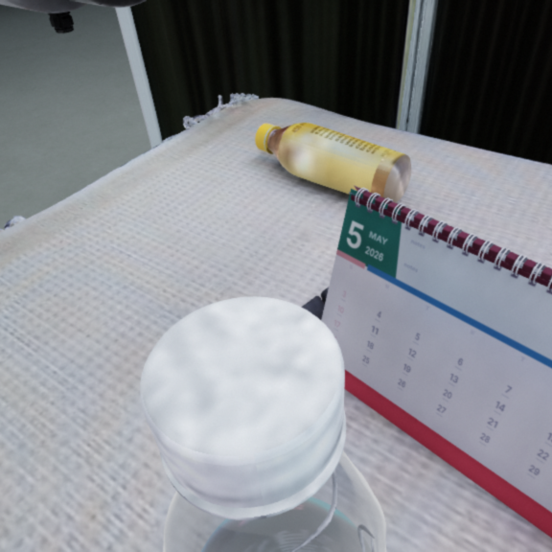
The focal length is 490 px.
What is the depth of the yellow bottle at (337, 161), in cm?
51.7
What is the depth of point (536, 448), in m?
0.263
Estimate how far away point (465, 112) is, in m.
1.005
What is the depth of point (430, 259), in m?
0.277
